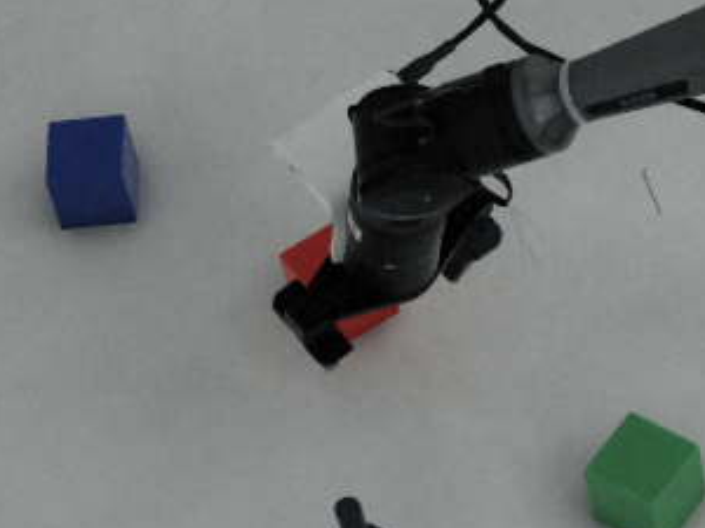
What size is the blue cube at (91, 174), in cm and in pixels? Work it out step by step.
Physical size ≈ 7.0 cm
Opposite edges: (85, 117), (97, 224)
Apparent size = √((97 - 85)² + (224 - 117)²) = 108 px
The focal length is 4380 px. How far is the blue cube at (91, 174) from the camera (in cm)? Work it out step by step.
Depth = focal length · physical size / apparent size = 4380 · 7.0 / 108 = 283.9 cm
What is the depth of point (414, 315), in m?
2.737
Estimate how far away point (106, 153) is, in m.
2.799
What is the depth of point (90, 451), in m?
2.709
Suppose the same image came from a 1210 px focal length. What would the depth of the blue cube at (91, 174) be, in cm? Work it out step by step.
Depth = focal length · physical size / apparent size = 1210 · 7.0 / 108 = 78.4 cm
